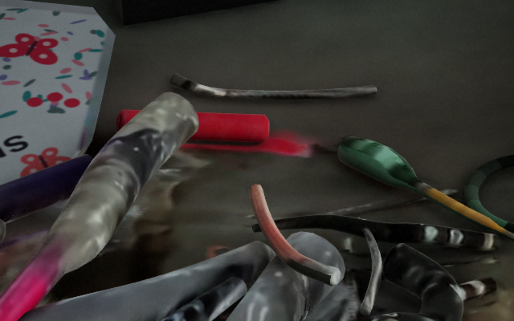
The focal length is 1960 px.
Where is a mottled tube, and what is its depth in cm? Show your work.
Pixel: (163, 135)
Edges: (72, 193), (117, 229)
Apparent span = sqrt((117 - 72)**2 + (229 - 193)**2) = 58 px
True span ~ 3.7 cm
Distance = focal length * true span / apparent span = 1960 * 3.7 / 58 = 125.0 cm
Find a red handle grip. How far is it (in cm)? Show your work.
Pixel: (226, 125)
Edges: (229, 141), (230, 113)
Apparent span = sqrt((230 - 229)**2 + (141 - 113)**2) = 28 px
True span ~ 2.0 cm
Distance = focal length * true span / apparent span = 1960 * 2.0 / 28 = 140.0 cm
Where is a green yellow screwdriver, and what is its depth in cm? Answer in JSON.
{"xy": [350, 151], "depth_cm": 135.0}
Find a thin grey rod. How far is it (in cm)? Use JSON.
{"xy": [332, 93], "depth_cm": 144.2}
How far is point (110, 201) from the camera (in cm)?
123.2
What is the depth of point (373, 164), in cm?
133.5
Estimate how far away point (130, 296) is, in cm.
118.7
